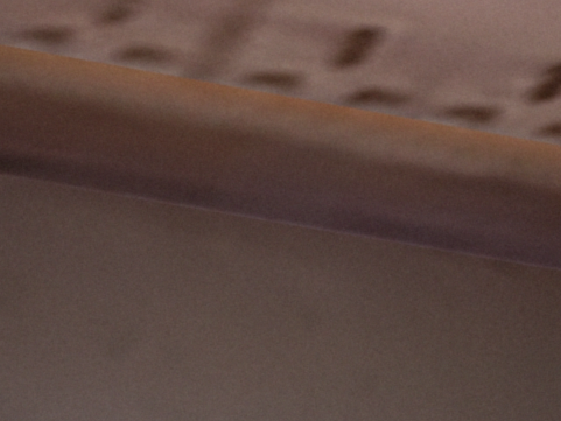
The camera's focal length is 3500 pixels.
The depth of the surface at [504, 104] is 61.8 centimeters.
Looking through the camera, the surface at [75, 4] is about 58.9 centimeters away.
Looking through the camera, the surface at [314, 15] is about 59.0 centimeters away.
The distance between the lens and the surface at [35, 27] is 59.7 centimeters.
Along the camera's viewing axis, the surface at [117, 19] is 59.3 centimeters out.
The camera is separated from the surface at [336, 16] by 59.1 centimeters.
The z-distance from the camera to the surface at [398, 6] is 58.7 centimeters.
Measured in 3D, the distance from the surface at [398, 6] to the surface at [336, 16] is 1.1 centimeters.
